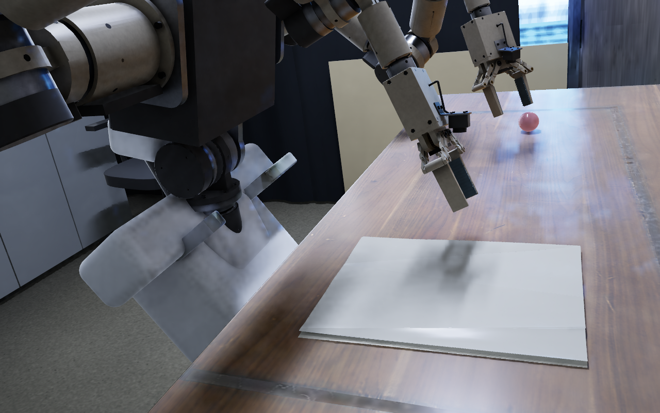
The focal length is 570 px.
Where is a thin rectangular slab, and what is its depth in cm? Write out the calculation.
Pixel: (523, 289)
Endpoints: (332, 280), (584, 306)
Size in pixels = √((584 - 332)² + (306 - 280)²) = 253 px
Physical size ≈ 29.0 cm
Depth = focal length × physical size / size in pixels = 570 × 29.0 / 253 = 65.3 cm
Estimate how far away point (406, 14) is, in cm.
273.2
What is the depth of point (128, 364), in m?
2.118
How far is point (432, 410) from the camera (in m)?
0.501
